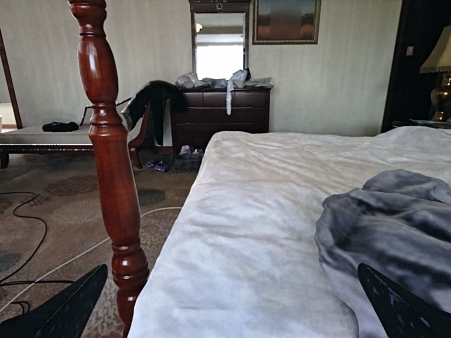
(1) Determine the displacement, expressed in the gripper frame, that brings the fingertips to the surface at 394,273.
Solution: 22.0 centimetres right, 17.0 centimetres down and 19.6 centimetres forward.
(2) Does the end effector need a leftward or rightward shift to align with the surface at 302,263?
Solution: Right.
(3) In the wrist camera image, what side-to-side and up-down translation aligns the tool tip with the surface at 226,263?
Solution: 0.2 centimetres left and 23.2 centimetres down.
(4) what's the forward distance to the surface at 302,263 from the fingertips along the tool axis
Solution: About 32.3 centimetres.
